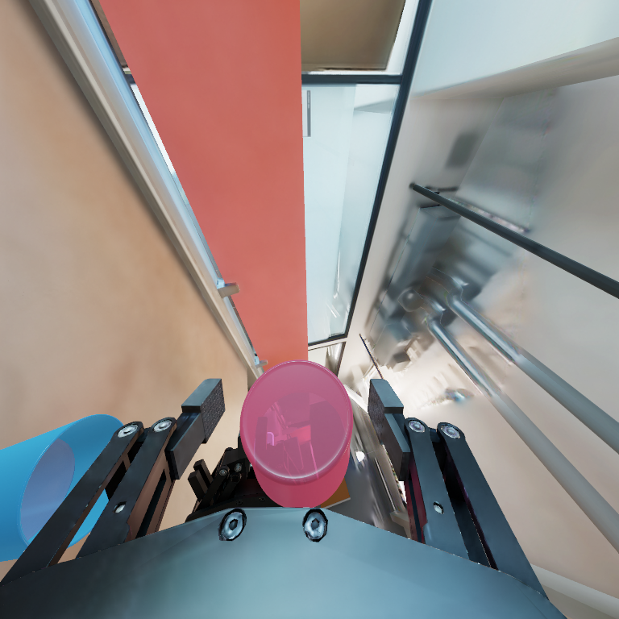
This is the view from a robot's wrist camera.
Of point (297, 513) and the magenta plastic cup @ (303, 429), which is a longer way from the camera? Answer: magenta plastic cup @ (303, 429)
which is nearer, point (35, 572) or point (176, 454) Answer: point (35, 572)
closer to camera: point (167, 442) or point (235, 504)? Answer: point (167, 442)
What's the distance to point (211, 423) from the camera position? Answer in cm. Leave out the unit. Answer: 8.1
